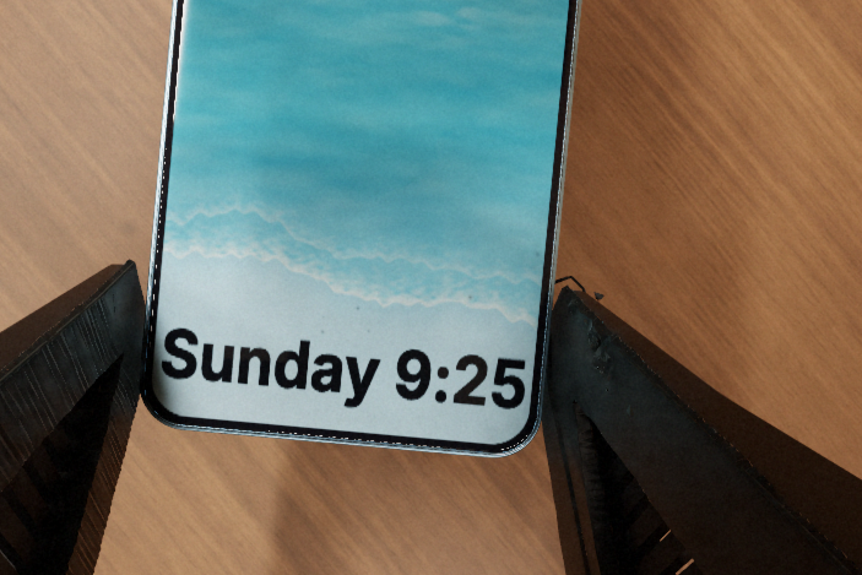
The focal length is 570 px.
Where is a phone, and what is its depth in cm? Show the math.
Position in the image: (374, 189)
Opposite edges: (159, 154), (563, 190)
Apparent span = sqrt((563 - 159)^2 + (190 - 154)^2) = 406 px
Physical span ≈ 7.0 cm
Depth = focal length * physical span / apparent span = 570 * 7.0 / 406 = 9.8 cm
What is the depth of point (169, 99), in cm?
9.9
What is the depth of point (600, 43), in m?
0.18
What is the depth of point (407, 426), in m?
0.10
